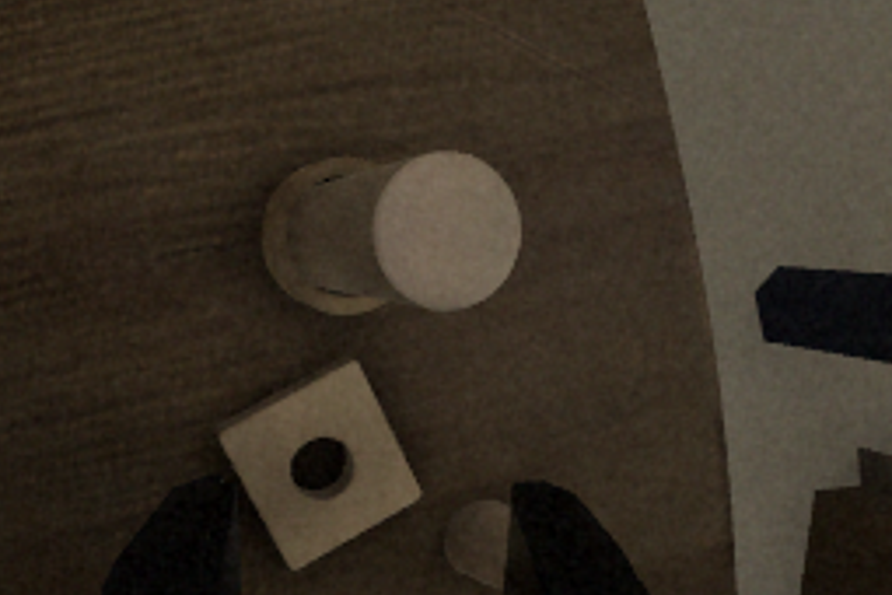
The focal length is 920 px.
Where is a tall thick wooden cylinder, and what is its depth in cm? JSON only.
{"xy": [446, 204], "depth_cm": 16.7}
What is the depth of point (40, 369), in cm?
23.6
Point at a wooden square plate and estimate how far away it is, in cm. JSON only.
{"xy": [341, 516], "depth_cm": 24.9}
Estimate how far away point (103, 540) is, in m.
0.243
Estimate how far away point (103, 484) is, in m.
0.242
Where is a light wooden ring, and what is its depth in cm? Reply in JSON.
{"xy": [302, 176], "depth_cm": 23.6}
